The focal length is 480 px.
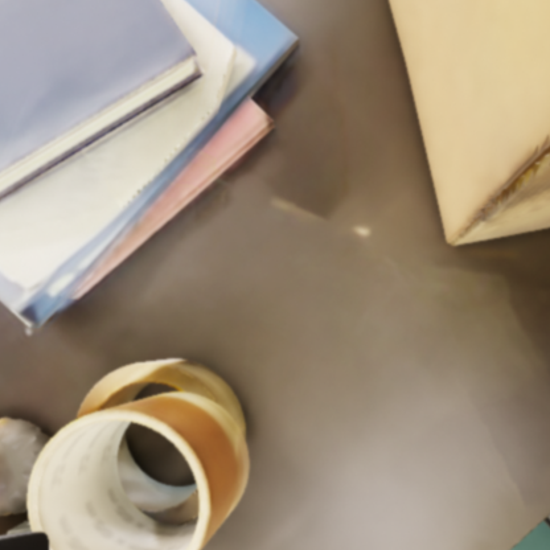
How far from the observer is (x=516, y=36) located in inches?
7.09

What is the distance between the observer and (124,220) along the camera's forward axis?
0.334 meters

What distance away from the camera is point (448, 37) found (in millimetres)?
251

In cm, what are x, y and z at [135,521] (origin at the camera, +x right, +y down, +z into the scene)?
(-8.1, 14.5, 27.6)

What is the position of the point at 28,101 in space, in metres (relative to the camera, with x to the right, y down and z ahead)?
(-0.145, -0.102, 0.314)

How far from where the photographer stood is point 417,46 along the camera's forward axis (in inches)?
12.29

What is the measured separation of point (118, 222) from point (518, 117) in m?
0.247

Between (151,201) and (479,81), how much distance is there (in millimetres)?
217

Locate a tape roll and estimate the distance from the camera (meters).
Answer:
(83, 525), 0.246 meters

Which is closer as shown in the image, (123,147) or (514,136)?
(514,136)

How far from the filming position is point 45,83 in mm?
315

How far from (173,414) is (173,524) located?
0.096 meters

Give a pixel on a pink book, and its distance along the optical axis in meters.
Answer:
(179, 195), 0.350 meters

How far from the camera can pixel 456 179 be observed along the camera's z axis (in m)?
0.282

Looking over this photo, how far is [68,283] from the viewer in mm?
323

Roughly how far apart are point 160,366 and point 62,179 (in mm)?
142

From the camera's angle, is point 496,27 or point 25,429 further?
point 25,429

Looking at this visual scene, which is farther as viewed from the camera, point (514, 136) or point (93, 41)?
point (93, 41)

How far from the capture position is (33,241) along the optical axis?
325mm
